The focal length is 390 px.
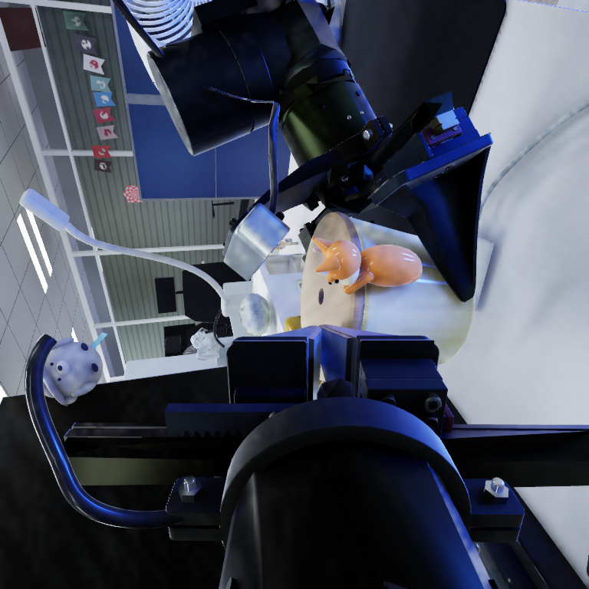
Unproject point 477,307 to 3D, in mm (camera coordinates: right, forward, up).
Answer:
(166, 352, -11)

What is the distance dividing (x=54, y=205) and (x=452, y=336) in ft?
1.78

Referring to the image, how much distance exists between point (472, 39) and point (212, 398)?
46.7cm

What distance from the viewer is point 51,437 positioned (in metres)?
0.09

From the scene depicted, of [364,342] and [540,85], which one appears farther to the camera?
[540,85]

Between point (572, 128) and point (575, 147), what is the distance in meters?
0.01

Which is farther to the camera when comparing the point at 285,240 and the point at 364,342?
the point at 285,240

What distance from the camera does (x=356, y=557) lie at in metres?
0.06

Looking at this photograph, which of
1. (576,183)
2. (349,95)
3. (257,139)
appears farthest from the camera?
(257,139)

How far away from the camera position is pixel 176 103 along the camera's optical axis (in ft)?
0.71

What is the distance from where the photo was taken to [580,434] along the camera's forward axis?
4.79 inches

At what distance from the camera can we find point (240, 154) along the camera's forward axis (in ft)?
5.86

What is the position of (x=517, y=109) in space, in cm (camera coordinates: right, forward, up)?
(16.9, 29.4, 14.0)

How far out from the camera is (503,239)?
31.7cm

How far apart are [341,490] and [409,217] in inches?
6.07

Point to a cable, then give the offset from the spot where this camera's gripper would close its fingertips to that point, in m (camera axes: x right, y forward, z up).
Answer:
(559, 121), offset (0.157, 0.043, 0.129)

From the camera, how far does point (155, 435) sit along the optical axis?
123 mm

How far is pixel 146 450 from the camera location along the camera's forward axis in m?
0.12
